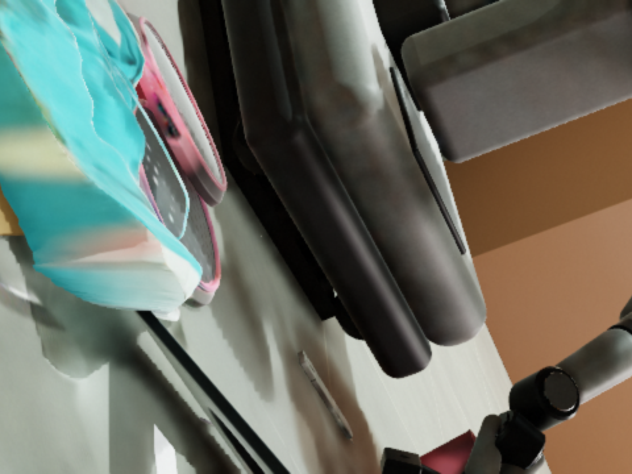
What depth would a depth sensor at the camera report for the long black board at (212, 404), in meters? Return JSON.
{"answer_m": 1.08}

What depth would a depth sensor at the camera report for the pink-rimmed grey disc at (202, 167), in meters? Return JSON.
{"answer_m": 1.45}

What depth would a depth sensor at the camera report for the surface at (65, 250), in meters? Return JSON.
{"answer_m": 1.03}

